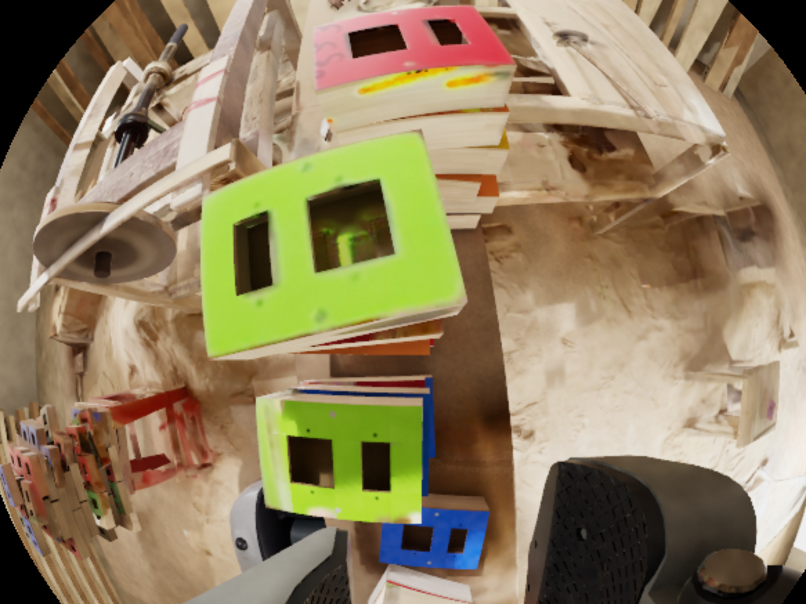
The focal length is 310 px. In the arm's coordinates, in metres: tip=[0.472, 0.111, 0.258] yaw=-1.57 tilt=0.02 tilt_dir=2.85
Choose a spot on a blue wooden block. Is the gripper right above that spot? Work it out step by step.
Blue wooden block: at (418, 545)
Going straight down, the gripper lands at: (429, 418)
Offset right in the picture: about -0.011 m
Offset up in the picture: about -0.187 m
Picture right, in the arm's axes = (cos(yaw), sin(yaw)) = (cos(-1.57), sin(-1.57)) = (0.001, -1.000)
Picture up, in the arm's axes = (-sin(yaw), cos(yaw)) = (1.000, 0.001)
Move = offset right * picture right + offset up * picture up = -0.011 * (0.001, -1.000) + (-0.187) * (1.000, 0.001) = (-0.187, 0.011) m
Target = tip + move = (0.472, 0.111) + (-0.187, 0.011) = (0.285, 0.122) m
Length of the move = sqrt((-0.187)^2 + 0.011^2) = 0.187 m
Lined up (within 0.02 m)? 0.187 >= 0.02, so no
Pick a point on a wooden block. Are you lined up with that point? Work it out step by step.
Wooden block: at (396, 393)
Going straight down, the gripper lands at: (429, 418)
Offset right in the picture: about -0.024 m
Offset up in the picture: about 0.019 m
Picture right, in the arm's axes = (cos(yaw), sin(yaw)) = (cos(-1.57), sin(-1.57)) = (0.001, -1.000)
Picture up, in the arm's axes = (-sin(yaw), cos(yaw)) = (1.000, 0.001)
Move = offset right * picture right + offset up * picture up = -0.024 * (0.001, -1.000) + 0.019 * (1.000, 0.001) = (0.019, 0.024) m
Target = tip + move = (0.472, 0.111) + (0.019, 0.024) = (0.491, 0.135) m
Length of the move = sqrt(0.019^2 + 0.024^2) = 0.031 m
Lined up (within 0.02 m)? 0.031 >= 0.02, so no
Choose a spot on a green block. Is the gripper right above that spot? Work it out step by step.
Green block: at (367, 242)
Going straight down, the gripper lands at: (429, 418)
Offset right in the picture: about -0.033 m
Offset up in the picture: about 0.102 m
Picture right, in the arm's axes = (cos(yaw), sin(yaw)) = (cos(-1.57), sin(-1.57)) = (0.001, -1.000)
Picture up, in the arm's axes = (-sin(yaw), cos(yaw)) = (1.000, 0.001)
Move = offset right * picture right + offset up * picture up = -0.033 * (0.001, -1.000) + 0.102 * (1.000, 0.001) = (0.102, 0.033) m
Target = tip + move = (0.472, 0.111) + (0.102, 0.033) = (0.574, 0.144) m
Length of the move = sqrt(0.102^2 + 0.033^2) = 0.107 m
Lined up (within 0.02 m)? 0.107 >= 0.02, so no
